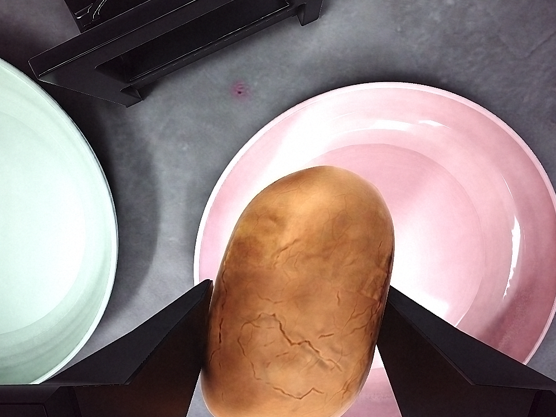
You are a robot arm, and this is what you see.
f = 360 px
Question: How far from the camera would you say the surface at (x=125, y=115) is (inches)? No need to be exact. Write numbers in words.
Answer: eight inches

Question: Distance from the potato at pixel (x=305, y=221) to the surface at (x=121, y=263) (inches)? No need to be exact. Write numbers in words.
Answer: six inches

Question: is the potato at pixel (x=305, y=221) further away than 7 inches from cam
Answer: no

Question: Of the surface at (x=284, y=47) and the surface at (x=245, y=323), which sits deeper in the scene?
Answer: the surface at (x=284, y=47)

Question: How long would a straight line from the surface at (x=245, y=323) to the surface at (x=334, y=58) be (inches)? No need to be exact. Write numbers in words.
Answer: six inches

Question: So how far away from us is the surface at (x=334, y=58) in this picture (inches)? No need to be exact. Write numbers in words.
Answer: eight inches

